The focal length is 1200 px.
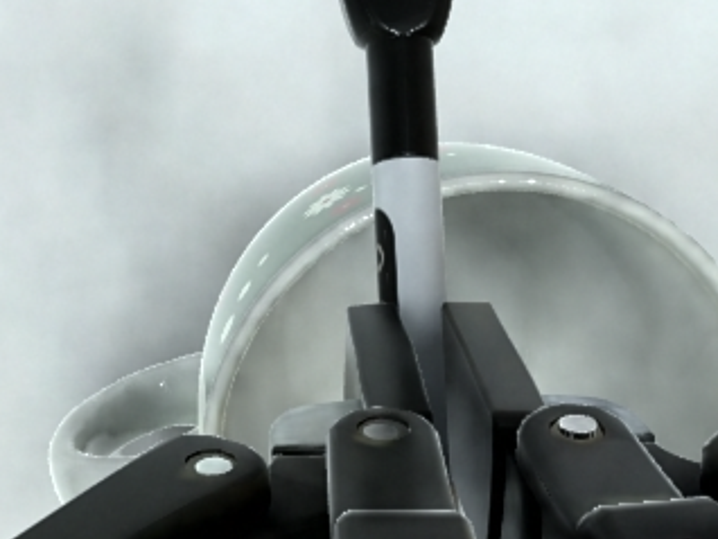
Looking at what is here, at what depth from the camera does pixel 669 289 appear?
11.03 inches

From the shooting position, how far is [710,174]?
1.110 feet

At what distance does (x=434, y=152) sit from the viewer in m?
0.176

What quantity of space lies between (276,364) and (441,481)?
0.201 metres

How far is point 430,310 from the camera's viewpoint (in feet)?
0.559

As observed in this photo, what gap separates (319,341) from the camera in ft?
1.057

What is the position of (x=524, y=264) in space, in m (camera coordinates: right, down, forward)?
(0.044, -0.001, 0.324)

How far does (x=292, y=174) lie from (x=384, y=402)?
0.600ft

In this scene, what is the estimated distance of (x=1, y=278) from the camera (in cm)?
31.4

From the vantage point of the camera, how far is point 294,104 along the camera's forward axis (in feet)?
1.033

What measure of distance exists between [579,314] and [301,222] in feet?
0.340

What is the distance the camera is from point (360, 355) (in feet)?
0.507

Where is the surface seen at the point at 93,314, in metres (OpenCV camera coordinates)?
(-0.072, 0.012, 0.320)

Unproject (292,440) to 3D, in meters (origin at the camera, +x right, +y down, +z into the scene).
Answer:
(-0.008, 0.020, 0.139)

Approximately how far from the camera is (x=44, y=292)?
0.317 meters

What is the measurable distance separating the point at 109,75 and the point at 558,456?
0.687 ft
